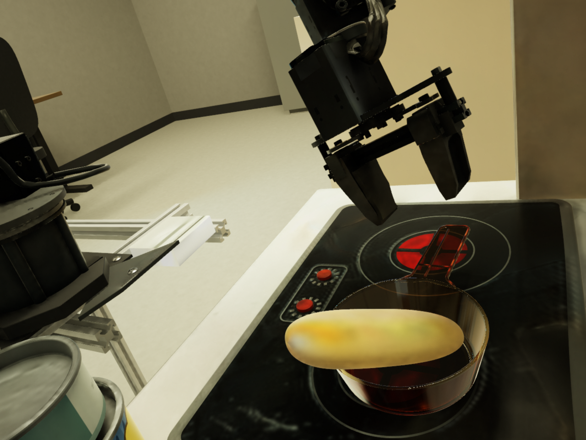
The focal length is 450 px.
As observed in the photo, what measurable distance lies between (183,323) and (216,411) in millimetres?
1355

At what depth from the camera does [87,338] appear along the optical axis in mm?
359

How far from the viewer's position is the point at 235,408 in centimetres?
24.3

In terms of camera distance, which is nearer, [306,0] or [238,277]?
[306,0]

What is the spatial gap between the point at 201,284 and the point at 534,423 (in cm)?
161.9

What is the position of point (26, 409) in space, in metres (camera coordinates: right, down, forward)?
(-0.103, 0.073, 0.172)

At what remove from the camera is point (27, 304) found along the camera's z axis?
0.344 m

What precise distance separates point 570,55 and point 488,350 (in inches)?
8.52

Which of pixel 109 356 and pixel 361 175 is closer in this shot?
pixel 361 175

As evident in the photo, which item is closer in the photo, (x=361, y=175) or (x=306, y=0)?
(x=306, y=0)

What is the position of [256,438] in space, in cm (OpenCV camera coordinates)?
(-1.8, 10.9, 22.2)

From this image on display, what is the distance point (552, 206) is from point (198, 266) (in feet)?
5.449

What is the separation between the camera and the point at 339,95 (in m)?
0.232

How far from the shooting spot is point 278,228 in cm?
201.5

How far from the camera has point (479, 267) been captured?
299mm

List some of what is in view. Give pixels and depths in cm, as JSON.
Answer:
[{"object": "yellow oblong toy food", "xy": [333, 349], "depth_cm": 19.9}]

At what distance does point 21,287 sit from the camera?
1.108 feet

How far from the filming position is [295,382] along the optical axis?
249mm
